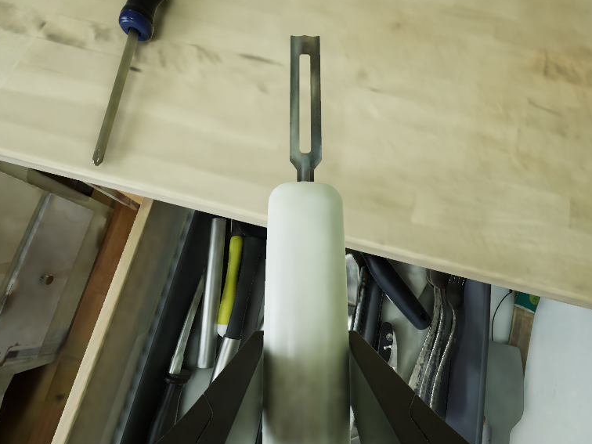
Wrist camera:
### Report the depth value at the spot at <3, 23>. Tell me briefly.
About 23.1 centimetres.

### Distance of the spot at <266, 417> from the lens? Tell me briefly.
It's 9.6 centimetres away.

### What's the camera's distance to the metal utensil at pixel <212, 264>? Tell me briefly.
Its depth is about 34.5 centimetres.

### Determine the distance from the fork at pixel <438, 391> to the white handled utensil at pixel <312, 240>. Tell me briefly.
33.7 centimetres

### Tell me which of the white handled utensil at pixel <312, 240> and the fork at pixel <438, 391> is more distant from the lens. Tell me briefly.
The fork is the more distant one.

